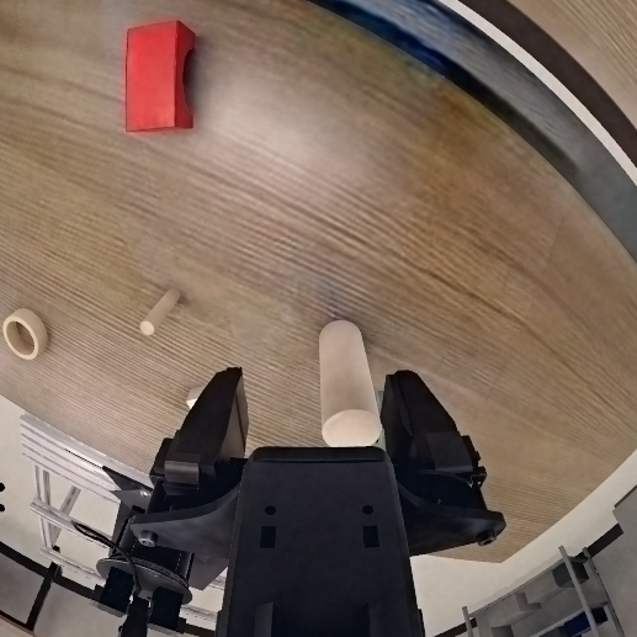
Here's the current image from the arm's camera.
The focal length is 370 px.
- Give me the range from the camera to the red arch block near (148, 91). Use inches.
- 6.0 inches
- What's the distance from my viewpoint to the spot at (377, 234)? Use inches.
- 8.7 inches
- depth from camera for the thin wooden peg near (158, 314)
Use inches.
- 8.0 inches
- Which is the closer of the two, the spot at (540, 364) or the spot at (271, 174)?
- the spot at (271, 174)
